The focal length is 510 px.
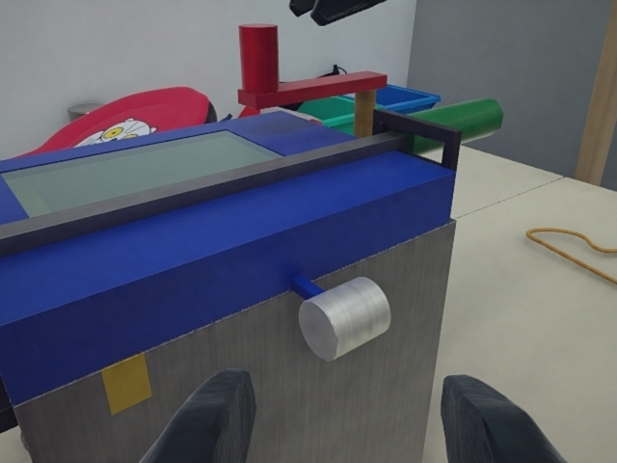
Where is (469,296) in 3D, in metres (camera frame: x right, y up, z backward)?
(0.137, -0.056, -0.434)

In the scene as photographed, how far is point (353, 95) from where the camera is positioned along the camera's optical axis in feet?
3.072

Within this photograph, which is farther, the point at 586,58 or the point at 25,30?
the point at 586,58

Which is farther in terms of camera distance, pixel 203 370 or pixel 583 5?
pixel 583 5

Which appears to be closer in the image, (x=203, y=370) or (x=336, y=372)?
(x=203, y=370)

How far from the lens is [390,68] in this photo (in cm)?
96.4

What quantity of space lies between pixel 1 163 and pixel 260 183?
0.095 meters

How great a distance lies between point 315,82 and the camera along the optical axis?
0.220 metres

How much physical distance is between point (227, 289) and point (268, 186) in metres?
0.043

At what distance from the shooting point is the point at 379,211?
0.517ft

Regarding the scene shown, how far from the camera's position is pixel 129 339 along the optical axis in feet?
0.391

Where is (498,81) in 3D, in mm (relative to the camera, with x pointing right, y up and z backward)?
(349, 275, -929)

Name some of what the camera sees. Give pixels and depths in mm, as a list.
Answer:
- grey strip (205, 185): 150 mm

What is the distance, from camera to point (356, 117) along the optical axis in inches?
9.62

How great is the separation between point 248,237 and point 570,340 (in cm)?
33.9

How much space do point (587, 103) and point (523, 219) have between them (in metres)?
0.456

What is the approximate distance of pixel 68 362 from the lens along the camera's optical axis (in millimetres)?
112

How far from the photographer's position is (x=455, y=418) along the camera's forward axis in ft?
0.301
